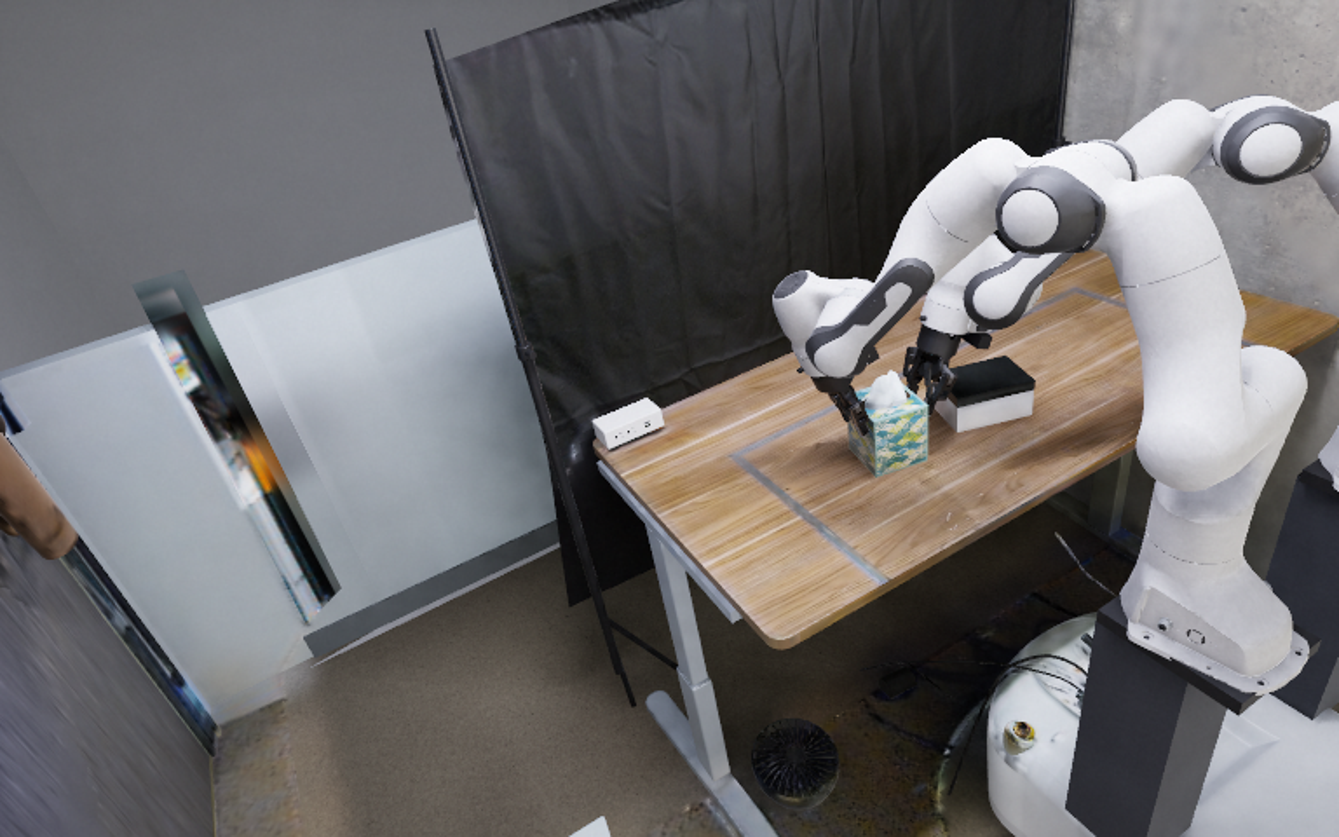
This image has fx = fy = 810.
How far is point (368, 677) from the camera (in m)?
2.50
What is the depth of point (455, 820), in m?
2.05
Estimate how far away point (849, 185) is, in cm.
188.7
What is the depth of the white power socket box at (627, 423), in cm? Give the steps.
Actual span ~ 15.6 cm
Edges: (596, 437), (660, 410)
Span in the image = sqrt((660 - 596)**2 + (437 - 410)**2) = 69 px
Depth = focal length * actual span / span in the image = 810 * 15.6 / 69 = 183.1 cm
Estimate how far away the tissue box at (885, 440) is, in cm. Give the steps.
Actual span ~ 15.8 cm
Edges: (859, 458), (927, 413)
Span in the image = sqrt((927 - 859)**2 + (458 - 413)**2) = 82 px
Depth = focal length * actual span / span in the image = 810 * 15.8 / 82 = 156.1 cm
